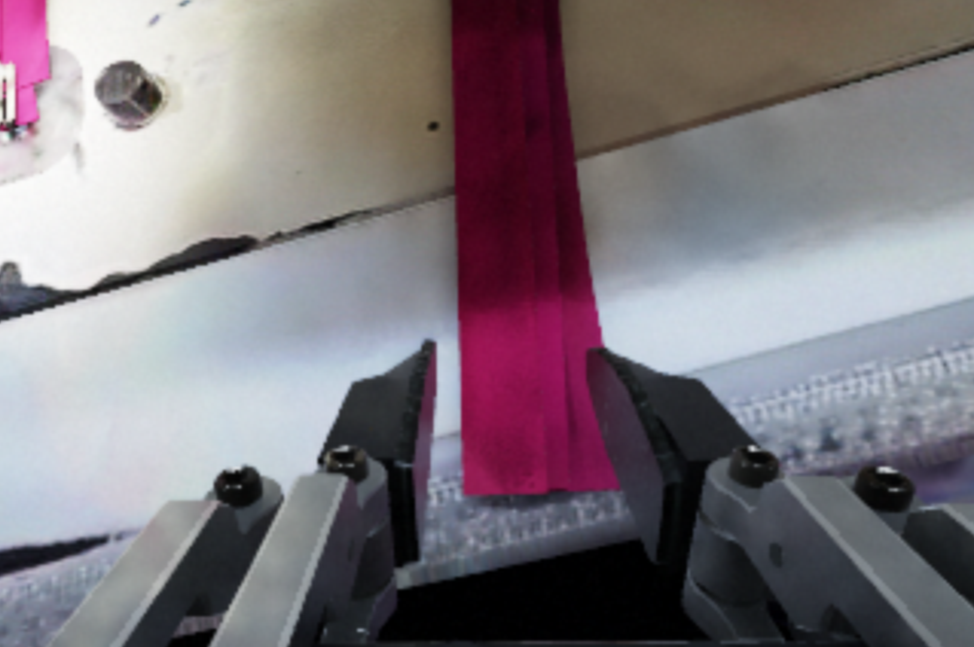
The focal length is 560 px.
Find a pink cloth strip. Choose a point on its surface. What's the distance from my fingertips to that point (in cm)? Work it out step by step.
Where the fingertips would meet: pixel (512, 358), depth: about 13.6 cm
Pink cloth strip: pixel (502, 312), depth: about 16.2 cm
Forward = object depth - fingertip depth = 16.2 - 13.6 = 2.6 cm
Right of the fingertips: about 0.1 cm
Down from the fingertips: about -1.4 cm
Total distance = sqrt(forward^2 + right^2 + down^2) = sqrt(2.6^2 + 0.1^2 + (-1.4)^2) = 3.0 cm
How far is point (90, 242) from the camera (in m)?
0.197
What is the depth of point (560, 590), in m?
0.846
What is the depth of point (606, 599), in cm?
83.4
